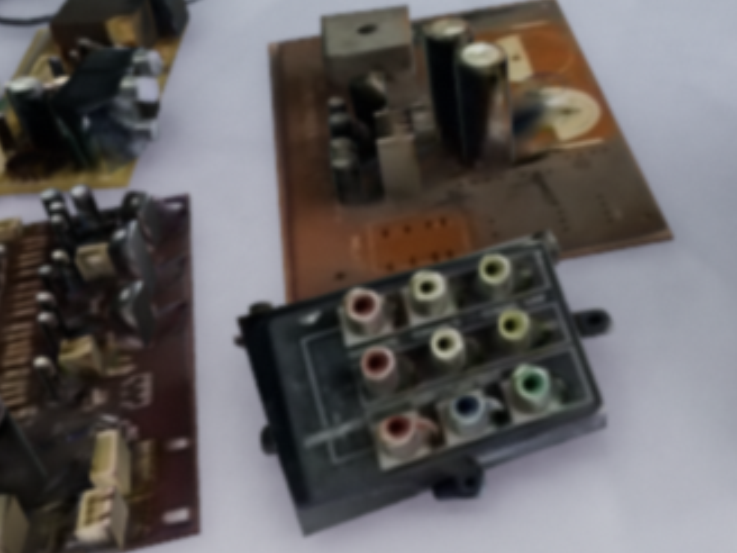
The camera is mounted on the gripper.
In camera coordinates, the spot at <41, 416> has a depth of 0.271 m.
Between the black rca jack block @ <493, 376> and the yellow circuit board @ <102, 75>, the greater distance from the camera belongs to the yellow circuit board.
Between the spot at <369, 468> and the spot at <459, 57>, the nearer to the camera turns out to be the spot at <369, 468>.
Of the spot at <421, 55> and the spot at <443, 394>, the one sitting further away is the spot at <421, 55>.
The estimated depth of the spot at <264, 448> from the camera is 0.246 m.
As the crow flies, the spot at <369, 468> to the black rca jack block @ <493, 376> is 0.035 m.
The straight-line distance between the spot at <421, 55> and the yellow circuit board @ <102, 75> is 0.113 m.
